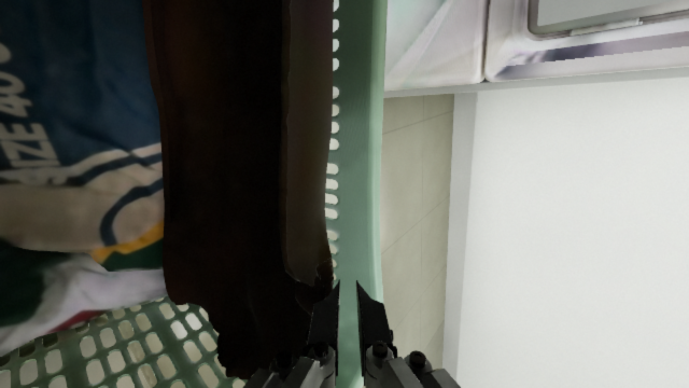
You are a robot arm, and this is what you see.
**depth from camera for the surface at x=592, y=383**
I'd estimate 1160 millimeters.

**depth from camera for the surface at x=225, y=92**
I'd estimate 254 millimeters.

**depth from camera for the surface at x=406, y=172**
I'd estimate 931 millimeters.

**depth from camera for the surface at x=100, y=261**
I'd estimate 275 millimeters.

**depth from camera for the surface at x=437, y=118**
I'd estimate 1043 millimeters.

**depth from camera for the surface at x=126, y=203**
I'd estimate 291 millimeters.

